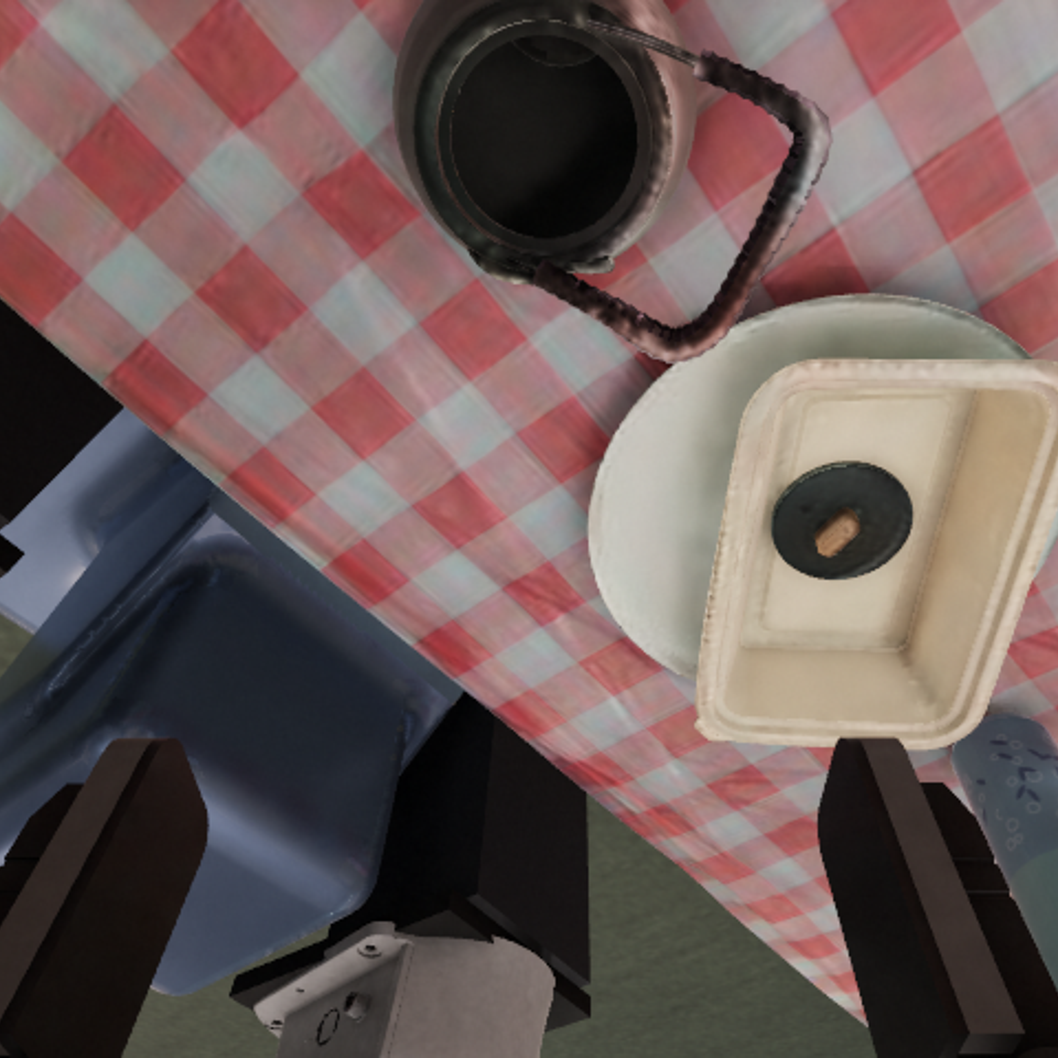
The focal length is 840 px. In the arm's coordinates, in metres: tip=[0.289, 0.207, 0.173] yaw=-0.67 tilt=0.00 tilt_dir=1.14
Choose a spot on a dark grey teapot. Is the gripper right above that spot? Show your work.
Dark grey teapot: pixel (514, 135)
Spot straight below the gripper: (547, 276)
Gap right in the image: about -0.012 m
Gap up in the image: about 0.041 m
Image right, in the arm's axes = (cos(yaw), sin(yaw)) = (cos(-0.67), sin(-0.67)) = (0.784, -0.621)
Image up, in the arm's axes = (-sin(yaw), cos(yaw)) = (0.621, 0.784)
Move = gap right * image right + gap up * image up = -0.012 * (0.784, -0.621) + 0.041 * (0.621, 0.784) = (0.016, 0.040) m
Target = tip + move = (0.289, 0.207) + (0.016, 0.040) = (0.305, 0.247) m
Distance to move = sqrt(0.016^2 + 0.040^2) = 0.043 m
Lined up (within 0.02 m)? 0.043 >= 0.02, so no
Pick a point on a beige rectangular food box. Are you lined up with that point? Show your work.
Beige rectangular food box: pixel (926, 417)
Spot straight below the gripper: (547, 276)
Gap right in the image: about 0.152 m
Gap up in the image: about -0.061 m
Image right, in the arm's axes = (cos(yaw), sin(yaw)) = (cos(-0.67), sin(-0.67)) = (0.784, -0.621)
Image up, in the arm's axes = (-sin(yaw), cos(yaw)) = (0.621, 0.784)
Move = gap right * image right + gap up * image up = 0.152 * (0.784, -0.621) + (-0.061) * (0.621, 0.784) = (0.081, -0.142) m
Target = tip + move = (0.289, 0.207) + (0.081, -0.142) = (0.370, 0.065) m
Distance to move = sqrt(0.081^2 + (-0.142)^2) = 0.163 m
Lined up (within 0.02 m)? 0.163 >= 0.02, so no
